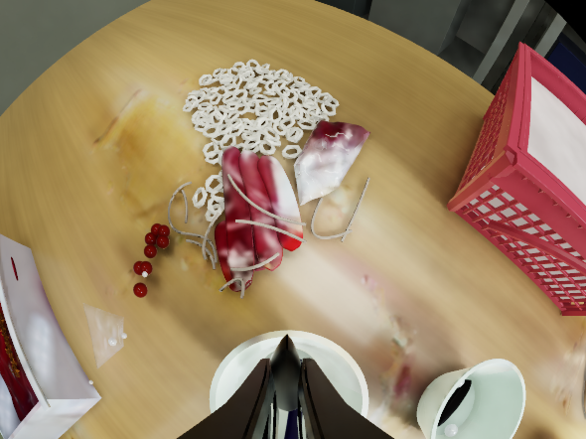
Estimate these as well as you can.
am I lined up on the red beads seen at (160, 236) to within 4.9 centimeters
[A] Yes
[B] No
[B]
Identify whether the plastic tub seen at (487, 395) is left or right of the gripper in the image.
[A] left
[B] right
[B]
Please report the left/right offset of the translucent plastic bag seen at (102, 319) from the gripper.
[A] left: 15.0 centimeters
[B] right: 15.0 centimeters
[A]
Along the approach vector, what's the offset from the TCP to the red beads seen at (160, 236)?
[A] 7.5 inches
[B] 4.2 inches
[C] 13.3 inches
[B]
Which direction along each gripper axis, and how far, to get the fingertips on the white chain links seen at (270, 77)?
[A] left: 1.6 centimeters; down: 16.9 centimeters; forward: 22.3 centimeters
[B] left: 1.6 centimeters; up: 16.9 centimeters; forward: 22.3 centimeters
[B]
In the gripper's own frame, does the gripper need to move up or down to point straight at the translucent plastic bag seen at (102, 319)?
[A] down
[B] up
[A]
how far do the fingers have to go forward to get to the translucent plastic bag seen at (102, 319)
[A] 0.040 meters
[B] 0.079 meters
[B]
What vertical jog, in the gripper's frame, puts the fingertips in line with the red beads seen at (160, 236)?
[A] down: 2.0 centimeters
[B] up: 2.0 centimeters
[B]
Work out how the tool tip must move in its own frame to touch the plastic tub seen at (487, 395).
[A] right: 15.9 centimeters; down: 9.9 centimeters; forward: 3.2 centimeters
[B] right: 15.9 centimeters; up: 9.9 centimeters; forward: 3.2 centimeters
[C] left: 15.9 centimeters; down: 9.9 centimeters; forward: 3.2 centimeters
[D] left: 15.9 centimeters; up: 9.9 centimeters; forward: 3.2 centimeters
[A]
